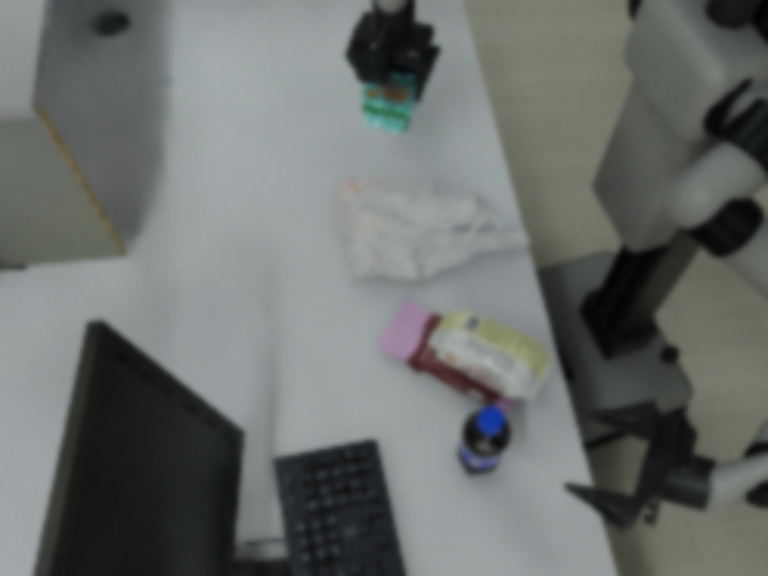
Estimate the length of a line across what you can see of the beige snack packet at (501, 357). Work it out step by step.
Real size ≈ 16.6 cm
Opposite edges: (440, 323), (545, 382)
Size in pixels = √((545 − 440)² + (382 − 323)²) = 120 px
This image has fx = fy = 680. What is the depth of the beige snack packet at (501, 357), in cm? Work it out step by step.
Distance = focal length × real size ÷ size in pixels = 680 × 16.6 ÷ 120 = 94.1 cm
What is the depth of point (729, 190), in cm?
84.7
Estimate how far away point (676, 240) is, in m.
1.282
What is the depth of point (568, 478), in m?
0.937
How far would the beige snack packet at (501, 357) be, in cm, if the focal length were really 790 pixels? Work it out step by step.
Distance = focal length × real size ÷ size in pixels = 790 × 16.6 ÷ 120 = 109.3 cm
